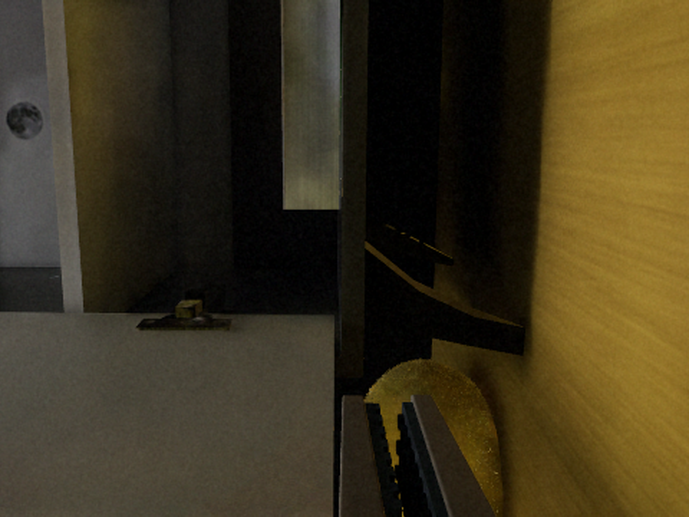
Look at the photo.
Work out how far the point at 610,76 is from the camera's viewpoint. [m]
It's 0.315 metres away.
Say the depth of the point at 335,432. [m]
Approximately 0.893 metres.
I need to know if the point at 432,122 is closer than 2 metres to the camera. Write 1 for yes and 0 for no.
1
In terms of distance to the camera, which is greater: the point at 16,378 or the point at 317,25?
The point at 317,25 is the more distant one.
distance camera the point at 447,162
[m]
0.740 metres.
